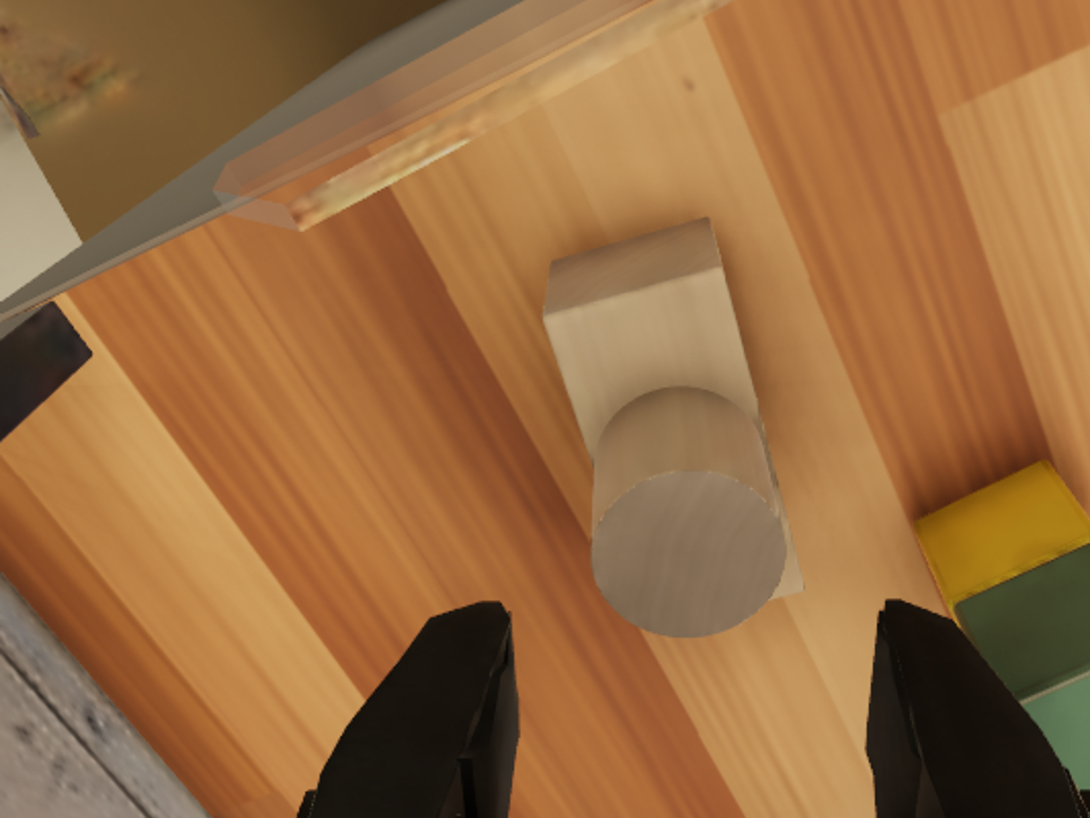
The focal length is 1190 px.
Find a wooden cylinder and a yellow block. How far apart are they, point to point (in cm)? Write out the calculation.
Wooden cylinder: at (654, 464), depth ≈ 16.6 cm
Yellow block: at (1050, 527), depth ≈ 21.1 cm
Offset across the image ≈ 7.1 cm
Depth offset = 21.1 - 16.6 = 4.5 cm
Straight-line distance = √(offset across the image² + depth offset²) = √(7.1² + 4.5²) = 8.4 cm
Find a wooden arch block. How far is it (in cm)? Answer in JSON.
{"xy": [662, 318], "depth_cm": 18.4}
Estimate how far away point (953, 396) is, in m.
0.223
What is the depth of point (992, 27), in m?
0.192
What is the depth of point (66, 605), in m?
0.240
